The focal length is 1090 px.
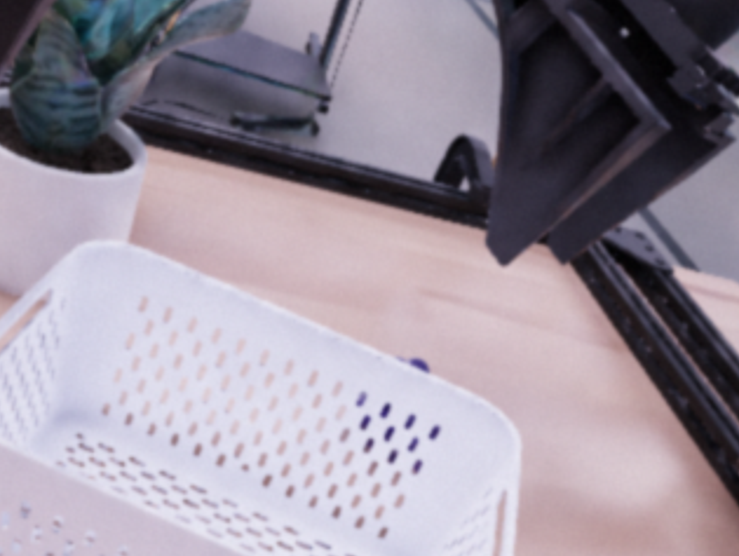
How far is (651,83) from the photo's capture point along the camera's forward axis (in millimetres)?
490

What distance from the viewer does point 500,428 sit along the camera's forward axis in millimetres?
444

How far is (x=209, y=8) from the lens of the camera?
1.616 ft

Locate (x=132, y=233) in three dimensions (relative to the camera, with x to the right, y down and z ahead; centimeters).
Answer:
(-14.0, -2.6, 63.8)

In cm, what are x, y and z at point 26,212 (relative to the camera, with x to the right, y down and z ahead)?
(-16.4, -3.1, 51.4)

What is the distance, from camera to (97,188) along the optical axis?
1.711 ft

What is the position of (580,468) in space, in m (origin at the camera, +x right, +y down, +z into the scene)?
(0.114, 0.105, 0.606)

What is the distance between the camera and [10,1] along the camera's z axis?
1.084ft

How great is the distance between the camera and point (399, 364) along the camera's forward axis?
447 mm

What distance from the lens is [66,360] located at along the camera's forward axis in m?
0.453

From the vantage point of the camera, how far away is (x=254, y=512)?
18.28 inches

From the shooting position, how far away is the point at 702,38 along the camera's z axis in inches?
16.86
